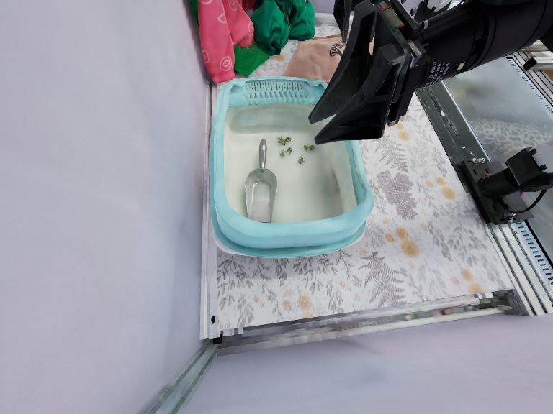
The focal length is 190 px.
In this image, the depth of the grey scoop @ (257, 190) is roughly 500 mm.
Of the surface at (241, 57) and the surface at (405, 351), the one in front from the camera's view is the surface at (405, 351).
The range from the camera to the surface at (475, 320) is 443 mm.
